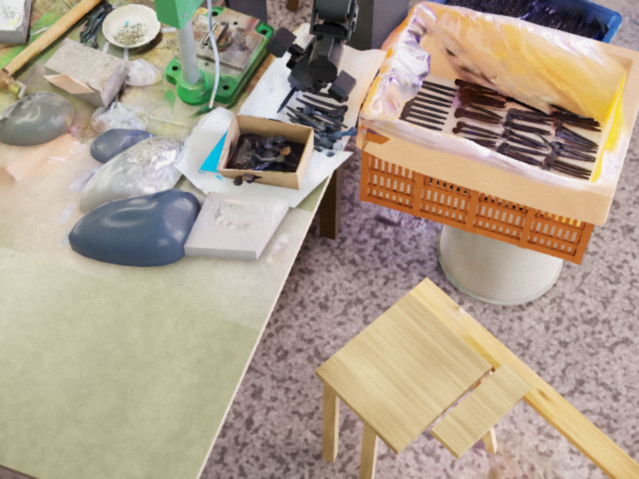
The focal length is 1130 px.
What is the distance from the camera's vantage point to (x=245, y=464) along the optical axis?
7.992ft

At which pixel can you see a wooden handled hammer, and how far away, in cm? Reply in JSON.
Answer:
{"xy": [27, 56], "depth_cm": 232.2}

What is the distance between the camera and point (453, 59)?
8.022 ft

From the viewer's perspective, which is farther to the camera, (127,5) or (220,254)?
(127,5)

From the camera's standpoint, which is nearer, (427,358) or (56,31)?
(427,358)

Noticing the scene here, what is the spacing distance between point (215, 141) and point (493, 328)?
0.82 m

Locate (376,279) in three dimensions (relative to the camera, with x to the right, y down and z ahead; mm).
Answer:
(136, 94, 2686)

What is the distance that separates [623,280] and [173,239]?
1.18m

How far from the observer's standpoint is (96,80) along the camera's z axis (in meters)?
2.24

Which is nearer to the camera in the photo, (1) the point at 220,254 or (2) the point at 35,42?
(1) the point at 220,254

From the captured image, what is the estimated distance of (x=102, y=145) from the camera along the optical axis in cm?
220.0

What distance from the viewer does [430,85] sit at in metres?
2.51

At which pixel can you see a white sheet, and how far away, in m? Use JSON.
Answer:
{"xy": [219, 117], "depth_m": 2.251}

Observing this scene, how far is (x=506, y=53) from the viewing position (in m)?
2.38

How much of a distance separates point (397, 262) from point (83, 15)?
0.92m

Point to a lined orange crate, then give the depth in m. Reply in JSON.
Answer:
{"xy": [547, 73], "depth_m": 2.393}

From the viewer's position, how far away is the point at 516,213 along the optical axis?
7.524 feet

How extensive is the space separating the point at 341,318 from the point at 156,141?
70.3cm

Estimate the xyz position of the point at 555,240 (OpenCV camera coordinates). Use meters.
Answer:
(0.486, 0.003, 2.323)

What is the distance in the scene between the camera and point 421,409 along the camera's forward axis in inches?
81.66
